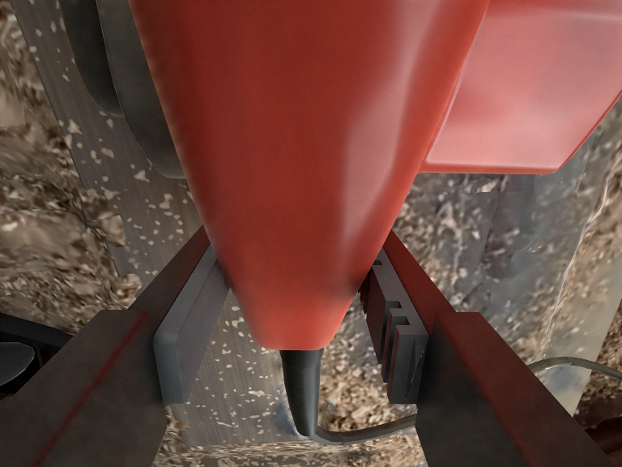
Checking: how far is the black planer cord at (x=327, y=439) from my camera right now?
[A] 8.8 centimetres [B] 28.5 centimetres [C] 15.8 centimetres [D] 51.3 centimetres
Answer: C
Could you estimate how much farther the point at (x=467, y=114) is from the camera than the point at (x=370, y=230)?
[A] 5.2 centimetres [B] 2.6 centimetres
Answer: A
How far from the camera would you say the point at (x=564, y=321) is?
[A] 5.9 centimetres [B] 12.5 centimetres [C] 26.5 centimetres
Answer: C
What's the depth to the point at (x=69, y=57)?
[A] 4.2 centimetres [B] 10.2 centimetres [C] 6.6 centimetres [D] 15.7 centimetres
Answer: D
